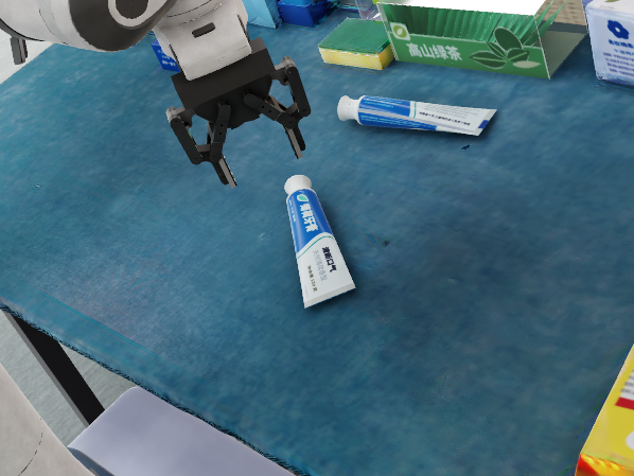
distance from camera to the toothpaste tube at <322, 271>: 119.4 cm
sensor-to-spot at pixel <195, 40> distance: 97.8 cm
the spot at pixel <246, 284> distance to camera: 124.5 cm
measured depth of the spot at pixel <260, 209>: 134.7 cm
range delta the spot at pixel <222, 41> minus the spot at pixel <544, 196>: -21.8 cm
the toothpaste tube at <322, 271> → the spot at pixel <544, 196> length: 25.3 cm
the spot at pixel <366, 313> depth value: 114.3 cm
